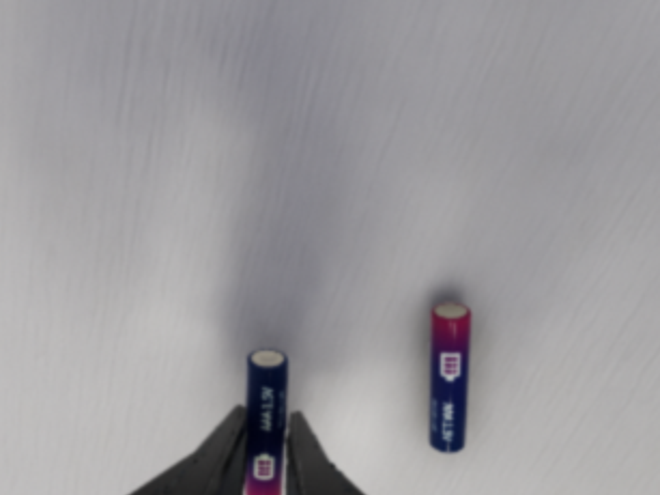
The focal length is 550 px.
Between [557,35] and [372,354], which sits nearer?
[557,35]

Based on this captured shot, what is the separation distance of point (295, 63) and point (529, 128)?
0.181 ft

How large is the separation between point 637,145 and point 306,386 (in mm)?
101

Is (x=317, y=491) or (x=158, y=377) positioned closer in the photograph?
(x=317, y=491)

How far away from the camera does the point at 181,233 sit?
5.50 inches

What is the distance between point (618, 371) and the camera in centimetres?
15.9

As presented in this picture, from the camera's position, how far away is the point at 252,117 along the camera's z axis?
13.1cm

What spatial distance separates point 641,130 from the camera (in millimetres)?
136

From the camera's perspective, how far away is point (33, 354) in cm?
15.0

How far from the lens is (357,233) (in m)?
0.14

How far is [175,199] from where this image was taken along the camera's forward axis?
0.14 metres

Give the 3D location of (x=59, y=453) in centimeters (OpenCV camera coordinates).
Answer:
(-8.6, 6.5, 16.2)

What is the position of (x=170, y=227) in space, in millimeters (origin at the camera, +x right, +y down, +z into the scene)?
(-41, -5, 139)

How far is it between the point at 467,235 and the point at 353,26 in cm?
5.6

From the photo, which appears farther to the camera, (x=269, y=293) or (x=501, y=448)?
(x=501, y=448)

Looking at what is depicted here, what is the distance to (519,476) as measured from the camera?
0.17 meters

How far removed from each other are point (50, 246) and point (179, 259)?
3.4 cm
